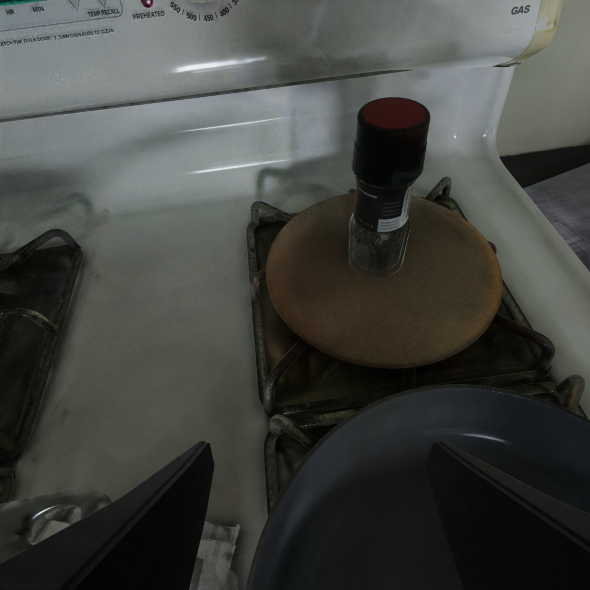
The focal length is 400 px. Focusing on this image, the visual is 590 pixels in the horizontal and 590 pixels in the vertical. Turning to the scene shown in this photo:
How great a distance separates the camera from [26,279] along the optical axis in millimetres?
412

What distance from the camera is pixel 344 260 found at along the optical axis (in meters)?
0.319

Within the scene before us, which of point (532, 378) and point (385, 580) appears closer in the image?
point (385, 580)

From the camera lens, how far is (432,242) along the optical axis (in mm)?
325

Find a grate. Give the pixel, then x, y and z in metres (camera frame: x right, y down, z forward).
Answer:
(541,343), at (0.170, 0.033, 0.274)

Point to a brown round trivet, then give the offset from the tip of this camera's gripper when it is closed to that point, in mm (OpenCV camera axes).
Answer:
[446,315], offset (100, -27, 175)

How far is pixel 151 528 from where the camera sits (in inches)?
2.53

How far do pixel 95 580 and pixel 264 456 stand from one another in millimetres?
233

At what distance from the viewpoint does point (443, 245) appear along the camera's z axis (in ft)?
1.058

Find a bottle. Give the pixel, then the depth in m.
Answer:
[372,258], 0.286 m

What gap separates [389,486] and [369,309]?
0.118m

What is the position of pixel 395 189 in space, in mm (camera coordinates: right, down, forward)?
(61, -63, 240)

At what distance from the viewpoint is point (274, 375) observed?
0.271 metres

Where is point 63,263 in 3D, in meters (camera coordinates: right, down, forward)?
(-0.239, -0.033, 0.410)

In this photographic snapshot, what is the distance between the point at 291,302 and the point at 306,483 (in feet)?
0.444

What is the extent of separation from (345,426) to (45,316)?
1.060ft

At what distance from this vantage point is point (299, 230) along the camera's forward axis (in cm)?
34.5

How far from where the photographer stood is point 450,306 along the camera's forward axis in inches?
11.23

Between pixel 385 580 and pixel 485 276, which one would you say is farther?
pixel 485 276
